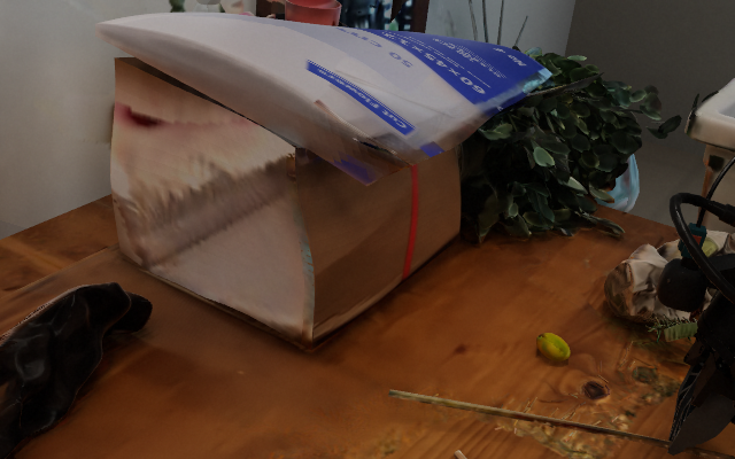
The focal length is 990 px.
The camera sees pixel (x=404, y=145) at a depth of sixty-seven centimetres.
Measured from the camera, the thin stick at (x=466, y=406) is seventy-two centimetres away.
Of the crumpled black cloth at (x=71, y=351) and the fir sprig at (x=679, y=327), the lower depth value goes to the crumpled black cloth.
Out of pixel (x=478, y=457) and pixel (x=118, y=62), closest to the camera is pixel (x=478, y=457).
